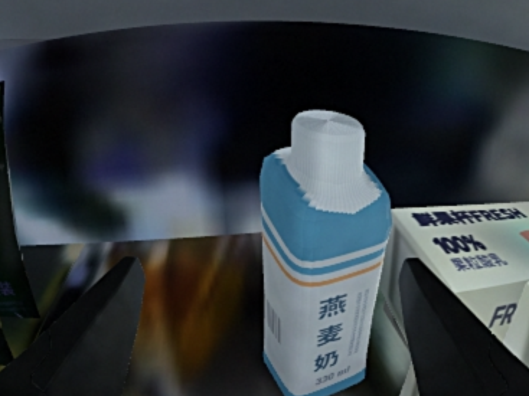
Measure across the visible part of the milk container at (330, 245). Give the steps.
True size: about 5.6 cm
Opposite edges: (263, 277), (380, 275)
Size in the image = sqrt((380 - 263)^2 + (277 - 275)^2) = 117 px
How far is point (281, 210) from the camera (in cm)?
14.9
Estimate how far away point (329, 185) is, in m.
0.145
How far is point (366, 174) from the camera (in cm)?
16.0
